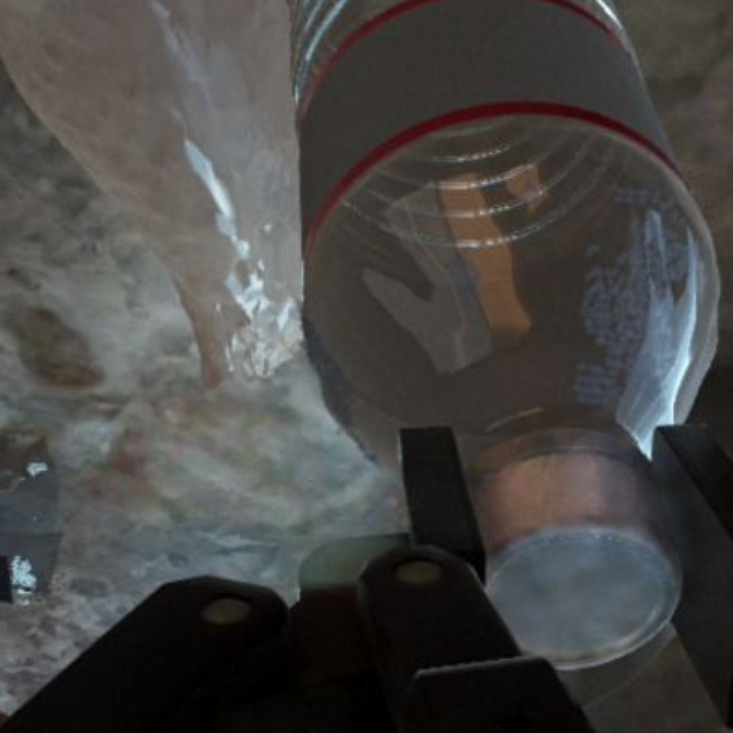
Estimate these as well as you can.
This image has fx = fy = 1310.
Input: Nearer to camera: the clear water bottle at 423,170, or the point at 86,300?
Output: clear water bottle at 423,170
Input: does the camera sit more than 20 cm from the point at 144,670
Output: No.
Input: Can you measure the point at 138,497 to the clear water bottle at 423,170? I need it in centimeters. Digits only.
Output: 38.9
